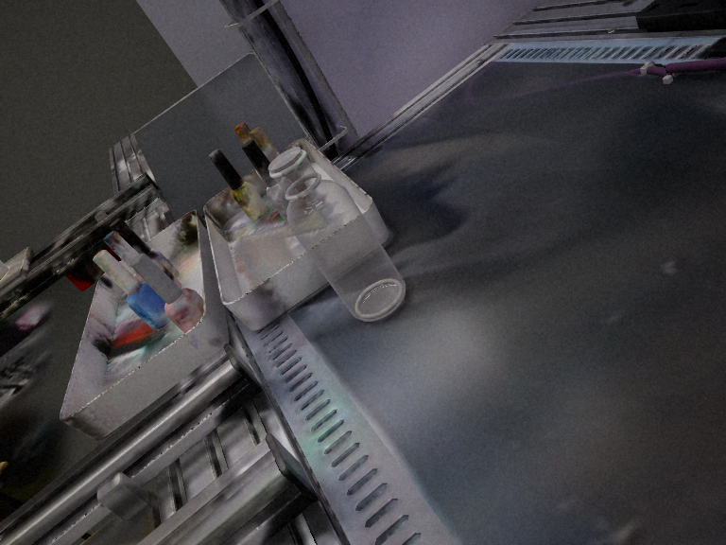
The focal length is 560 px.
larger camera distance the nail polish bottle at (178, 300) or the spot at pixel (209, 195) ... the spot at pixel (209, 195)
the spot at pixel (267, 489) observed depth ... 268 mm
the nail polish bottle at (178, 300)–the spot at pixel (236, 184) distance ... 181 mm
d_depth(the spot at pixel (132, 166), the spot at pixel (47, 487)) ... 920 mm
